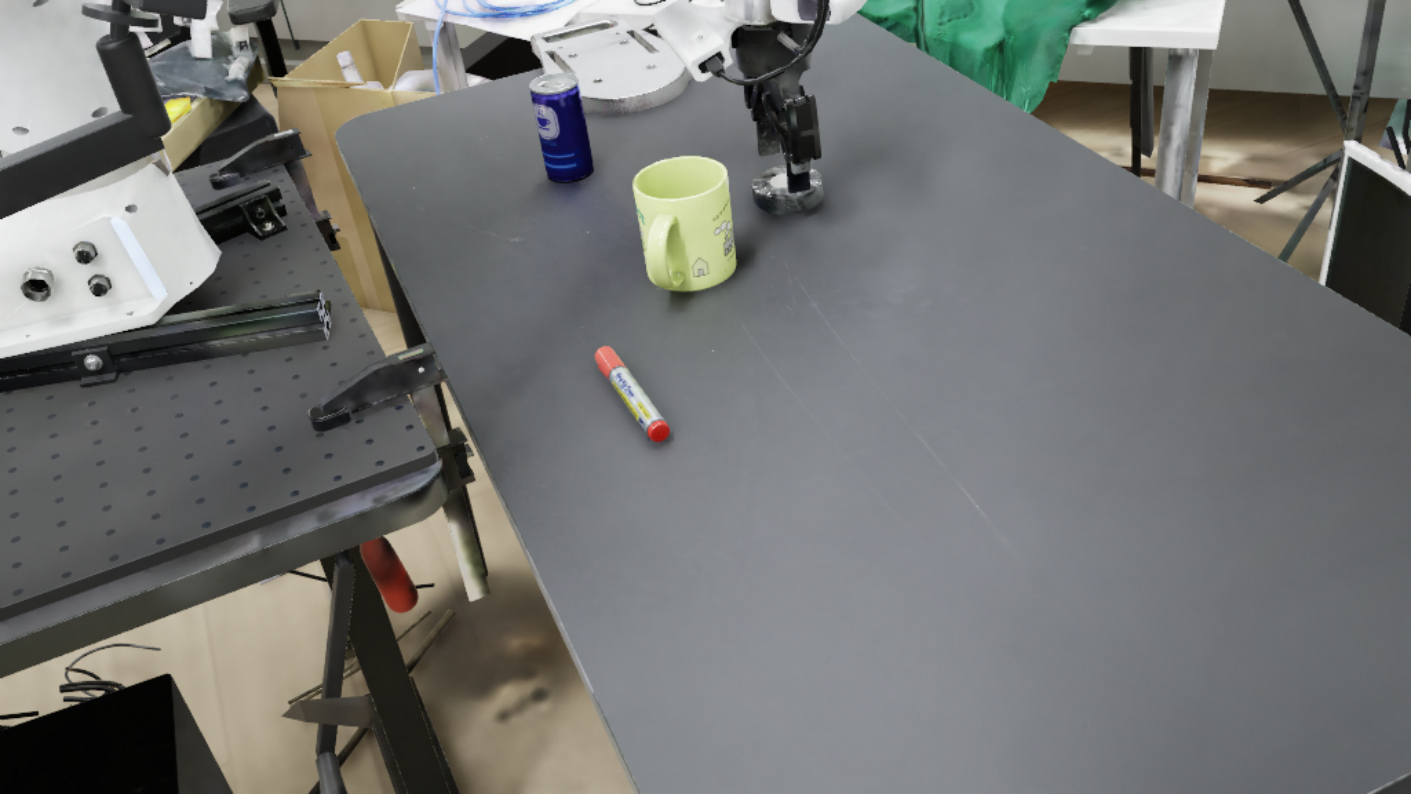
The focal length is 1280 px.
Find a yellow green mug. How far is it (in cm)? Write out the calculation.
Position in the image: (682, 262)
Opposite edges: (677, 157), (693, 290)
Span in pixels = √((693 − 677)² + (290 − 157)²) = 134 px
Actual span ≈ 12.6 cm
Distance = focal length × actual span / span in pixels = 1280 × 12.6 / 134 = 120.4 cm
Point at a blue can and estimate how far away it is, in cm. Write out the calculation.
Position in the image: (575, 156)
Opposite edges: (551, 73), (572, 181)
Span in pixels = √((572 − 551)² + (181 − 73)²) = 110 px
Actual span ≈ 11.6 cm
Distance = focal length × actual span / span in pixels = 1280 × 11.6 / 110 = 135.0 cm
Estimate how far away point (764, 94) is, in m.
1.21
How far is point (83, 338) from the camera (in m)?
1.02
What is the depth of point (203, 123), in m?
2.31
